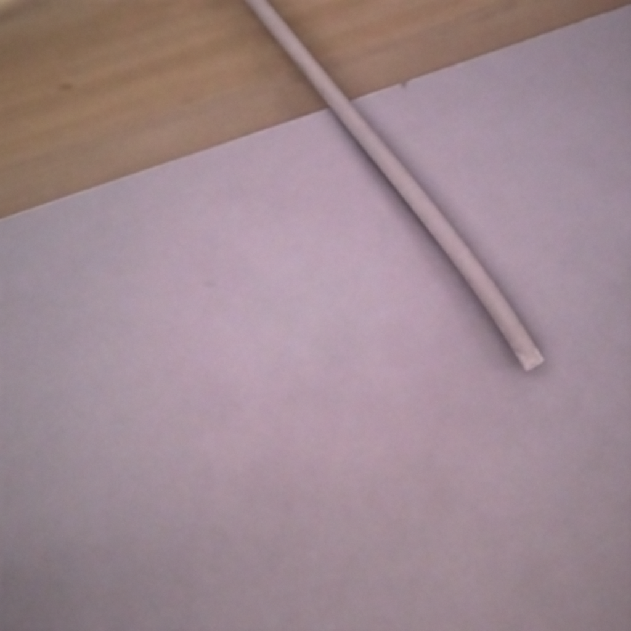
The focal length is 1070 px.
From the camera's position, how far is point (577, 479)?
1.004 ft

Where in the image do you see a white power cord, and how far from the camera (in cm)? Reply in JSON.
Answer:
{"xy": [352, 123], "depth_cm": 33.6}

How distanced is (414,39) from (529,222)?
0.285 feet

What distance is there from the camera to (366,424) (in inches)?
12.36

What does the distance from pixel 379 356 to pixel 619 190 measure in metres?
0.092

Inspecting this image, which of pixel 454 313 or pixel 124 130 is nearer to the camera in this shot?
pixel 454 313

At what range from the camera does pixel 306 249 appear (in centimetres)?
33.2

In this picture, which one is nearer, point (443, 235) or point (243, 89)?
point (443, 235)

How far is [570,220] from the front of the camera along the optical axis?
1.083ft

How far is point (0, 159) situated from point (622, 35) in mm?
212

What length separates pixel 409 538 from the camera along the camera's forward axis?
303 millimetres

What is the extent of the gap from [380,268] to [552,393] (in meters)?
0.063

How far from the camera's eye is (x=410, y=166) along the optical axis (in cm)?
33.8

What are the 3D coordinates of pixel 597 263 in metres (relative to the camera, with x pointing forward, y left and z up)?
(0.325, -0.086, 0.016)

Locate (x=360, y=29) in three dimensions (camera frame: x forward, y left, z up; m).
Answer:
(0.377, -0.016, 0.101)

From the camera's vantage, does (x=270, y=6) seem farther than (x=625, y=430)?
Yes

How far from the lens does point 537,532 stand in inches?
11.90

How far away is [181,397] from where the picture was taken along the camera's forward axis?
0.319 meters
